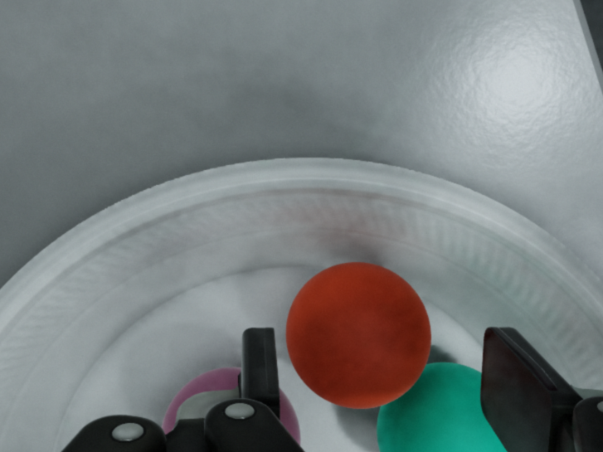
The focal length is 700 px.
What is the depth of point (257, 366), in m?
0.141
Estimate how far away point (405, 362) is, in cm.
17.8
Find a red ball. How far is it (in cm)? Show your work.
Pixel: (340, 335)
Edge pixels: (358, 262), (358, 408)
Size in the image = 408 − 262 = 146 px
True size ≈ 3.8 cm
Depth = focal length × true size ÷ size in the image = 700 × 3.8 ÷ 146 = 18.2 cm
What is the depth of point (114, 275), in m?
0.193
